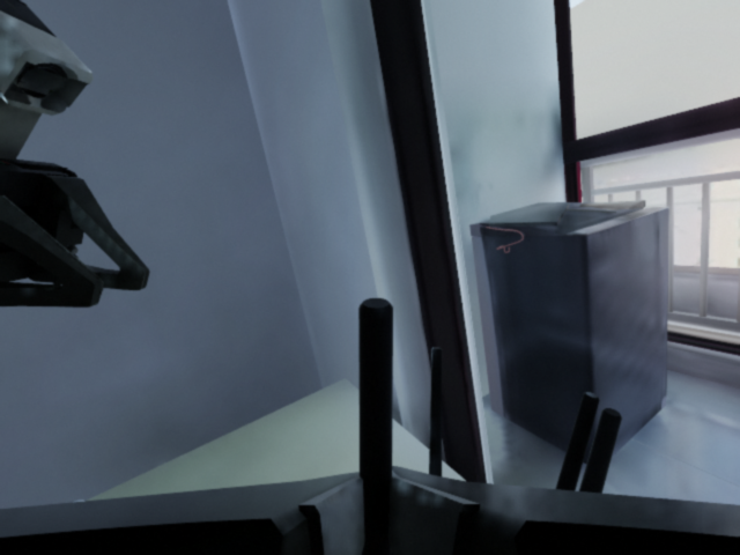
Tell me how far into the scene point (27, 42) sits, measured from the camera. Approx. 14.0 cm.
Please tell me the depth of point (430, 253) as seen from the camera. Approx. 63.3 cm.
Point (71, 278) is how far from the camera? Approx. 15.8 cm.
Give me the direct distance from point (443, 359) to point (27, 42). Approx. 68.5 cm.
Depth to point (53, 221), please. Approx. 19.2 cm.
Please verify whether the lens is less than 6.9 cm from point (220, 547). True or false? True.
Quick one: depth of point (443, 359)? Approx. 69.0 cm.
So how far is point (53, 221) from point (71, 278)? Approx. 6.3 cm.
